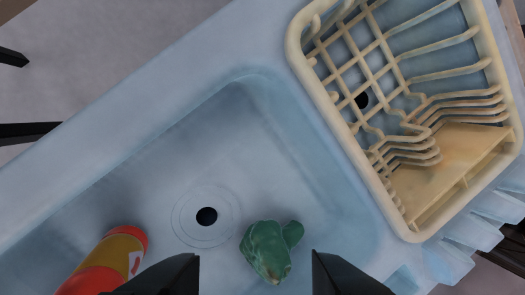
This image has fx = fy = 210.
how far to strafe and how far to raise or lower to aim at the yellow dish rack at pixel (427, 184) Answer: right 136 mm and up 36 mm
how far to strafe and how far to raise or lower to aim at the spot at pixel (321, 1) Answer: right 37 mm and up 139 mm
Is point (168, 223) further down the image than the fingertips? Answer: no
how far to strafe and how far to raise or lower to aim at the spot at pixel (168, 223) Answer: left 73 mm and up 4 mm
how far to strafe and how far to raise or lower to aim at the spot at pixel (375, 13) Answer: right 106 mm and up 187 mm
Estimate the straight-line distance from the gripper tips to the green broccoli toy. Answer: 60 mm
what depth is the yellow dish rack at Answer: 170 mm
